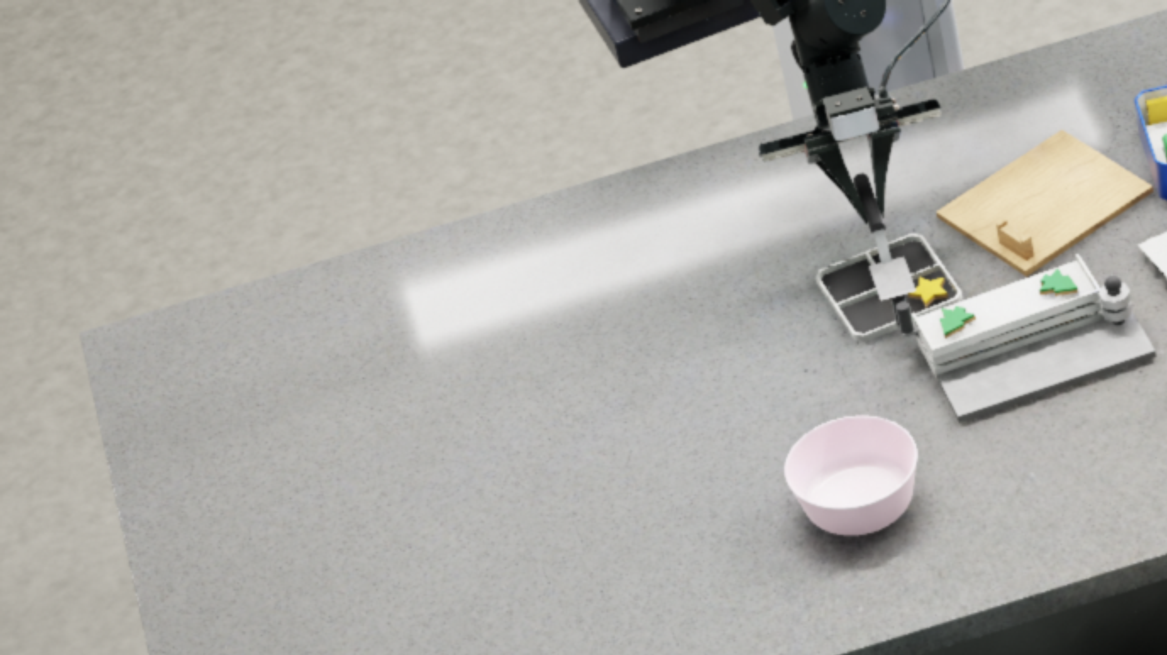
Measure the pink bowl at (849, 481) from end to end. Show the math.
Actual size ~ 11.8 cm
Edges: (784, 475), (914, 475)
Apparent size = 914 - 784 = 130 px
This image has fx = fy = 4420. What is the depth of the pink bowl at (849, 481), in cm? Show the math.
Depth = focal length * actual size / apparent size = 4420 * 11.8 / 130 = 401.2 cm
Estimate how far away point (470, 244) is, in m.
4.294
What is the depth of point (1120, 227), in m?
4.158
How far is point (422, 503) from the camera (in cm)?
403.5
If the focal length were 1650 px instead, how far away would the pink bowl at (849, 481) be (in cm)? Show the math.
Depth = focal length * actual size / apparent size = 1650 * 11.8 / 130 = 149.8 cm
